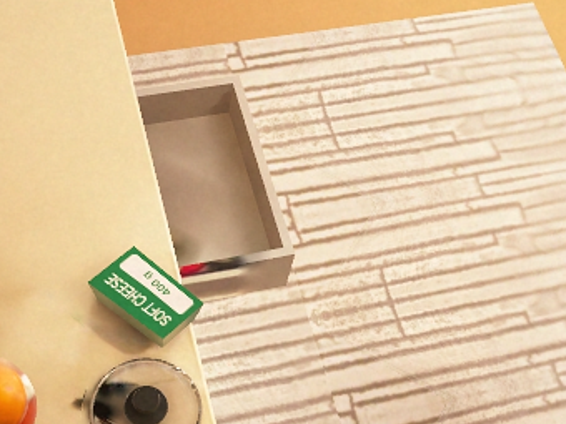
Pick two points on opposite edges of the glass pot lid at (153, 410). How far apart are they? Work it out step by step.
Physical span ≈ 16.7 cm
Opposite edges: (88, 410), (203, 410)
Span in pixels = 203 - 88 = 115 px
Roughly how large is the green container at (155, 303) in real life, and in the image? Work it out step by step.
Physical span ≈ 14.9 cm
Opposite edges: (107, 266), (184, 328)
Span in pixels = sqrt((184 - 107)^2 + (328 - 266)^2) = 99 px
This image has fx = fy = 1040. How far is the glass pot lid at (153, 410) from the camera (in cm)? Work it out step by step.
Distance = focal length * physical span / span in pixels = 1040 * 16.7 / 115 = 151.0 cm
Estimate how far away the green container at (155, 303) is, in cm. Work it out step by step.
Distance = focal length * physical span / span in pixels = 1040 * 14.9 / 99 = 156.5 cm
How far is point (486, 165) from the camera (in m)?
2.838
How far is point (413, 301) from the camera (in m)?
2.616
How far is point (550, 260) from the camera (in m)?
2.731
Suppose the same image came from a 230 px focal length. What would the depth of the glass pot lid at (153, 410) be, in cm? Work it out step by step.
Distance = focal length * physical span / span in pixels = 230 * 16.7 / 115 = 33.4 cm
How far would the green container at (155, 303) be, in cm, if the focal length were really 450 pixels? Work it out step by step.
Distance = focal length * physical span / span in pixels = 450 * 14.9 / 99 = 67.7 cm
